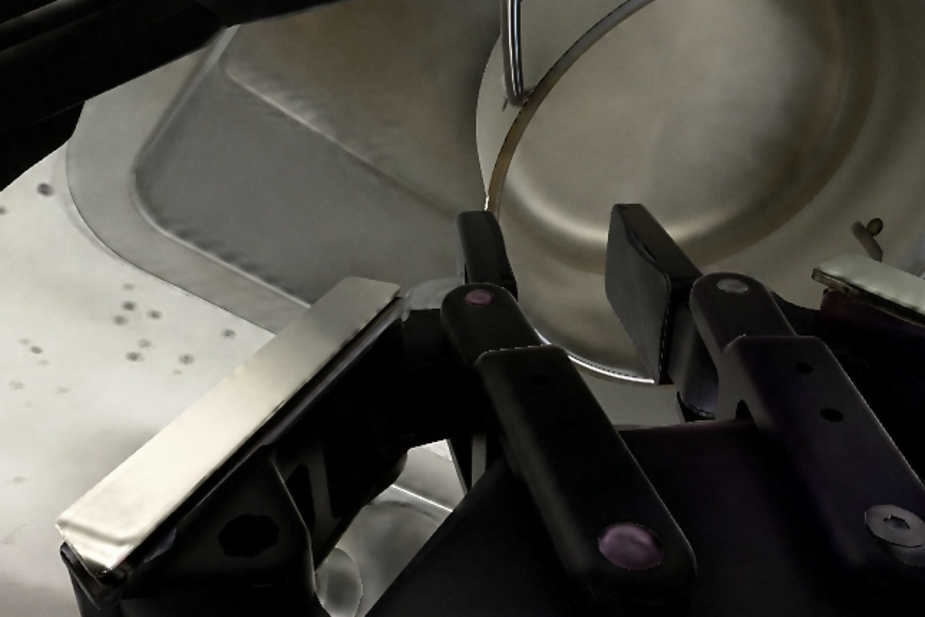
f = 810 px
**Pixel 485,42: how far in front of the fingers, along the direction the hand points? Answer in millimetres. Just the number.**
80

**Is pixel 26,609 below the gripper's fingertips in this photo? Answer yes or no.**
yes

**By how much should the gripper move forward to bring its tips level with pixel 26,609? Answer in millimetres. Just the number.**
46

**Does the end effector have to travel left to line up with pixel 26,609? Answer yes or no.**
yes

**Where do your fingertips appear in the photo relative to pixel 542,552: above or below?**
above

